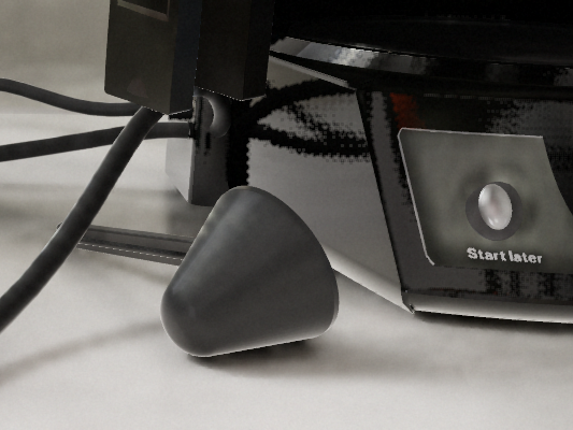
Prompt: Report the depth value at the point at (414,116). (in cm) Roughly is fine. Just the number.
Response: 35

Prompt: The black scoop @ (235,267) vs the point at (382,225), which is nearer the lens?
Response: black scoop @ (235,267)

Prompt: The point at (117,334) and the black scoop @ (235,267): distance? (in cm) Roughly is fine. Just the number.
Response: 4

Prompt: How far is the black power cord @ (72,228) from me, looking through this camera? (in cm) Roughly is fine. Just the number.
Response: 32

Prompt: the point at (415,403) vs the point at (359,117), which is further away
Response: point at (359,117)

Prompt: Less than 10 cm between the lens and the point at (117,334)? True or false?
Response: False

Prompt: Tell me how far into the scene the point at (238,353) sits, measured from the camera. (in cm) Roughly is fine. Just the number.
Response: 31

